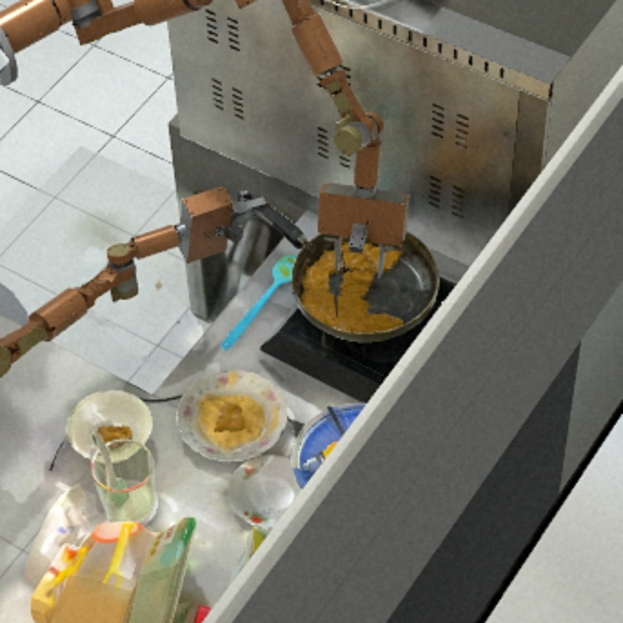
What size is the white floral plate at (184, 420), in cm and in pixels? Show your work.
Real size ≈ 20.4 cm
Edge pixels: (176, 415), (286, 415)
Size in pixels = 286 - 176 = 110 px
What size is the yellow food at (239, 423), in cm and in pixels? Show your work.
Real size ≈ 12.4 cm
Edge pixels: (197, 423), (265, 423)
Size in pixels = 265 - 197 = 68 px
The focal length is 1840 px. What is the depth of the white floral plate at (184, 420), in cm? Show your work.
Depth = focal length × real size / size in pixels = 1840 × 20.4 / 110 = 341.2 cm
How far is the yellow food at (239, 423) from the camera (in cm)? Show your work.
Depth = focal length × real size / size in pixels = 1840 × 12.4 / 68 = 335.5 cm
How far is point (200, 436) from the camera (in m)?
3.38
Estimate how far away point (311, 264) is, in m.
3.44
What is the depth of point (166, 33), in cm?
503.1
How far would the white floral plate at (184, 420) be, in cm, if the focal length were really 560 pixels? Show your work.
Depth = focal length × real size / size in pixels = 560 × 20.4 / 110 = 103.9 cm
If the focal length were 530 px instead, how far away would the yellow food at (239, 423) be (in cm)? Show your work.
Depth = focal length × real size / size in pixels = 530 × 12.4 / 68 = 96.6 cm
